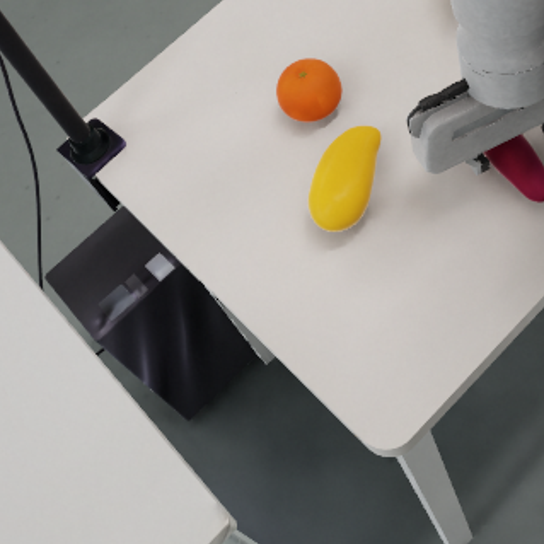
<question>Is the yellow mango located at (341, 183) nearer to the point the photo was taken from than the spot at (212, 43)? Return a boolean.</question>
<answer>true</answer>
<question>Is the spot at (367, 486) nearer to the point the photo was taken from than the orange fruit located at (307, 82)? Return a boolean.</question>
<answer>false</answer>
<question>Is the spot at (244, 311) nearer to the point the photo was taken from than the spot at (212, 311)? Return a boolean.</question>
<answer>true</answer>
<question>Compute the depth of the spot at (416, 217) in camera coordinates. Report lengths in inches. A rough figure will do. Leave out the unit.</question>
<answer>33</answer>
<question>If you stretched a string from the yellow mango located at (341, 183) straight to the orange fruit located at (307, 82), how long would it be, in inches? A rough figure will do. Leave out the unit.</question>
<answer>6</answer>
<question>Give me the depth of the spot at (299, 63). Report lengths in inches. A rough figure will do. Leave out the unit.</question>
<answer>36</answer>
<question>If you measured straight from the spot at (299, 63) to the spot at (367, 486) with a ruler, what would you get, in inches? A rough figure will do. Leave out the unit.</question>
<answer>34</answer>
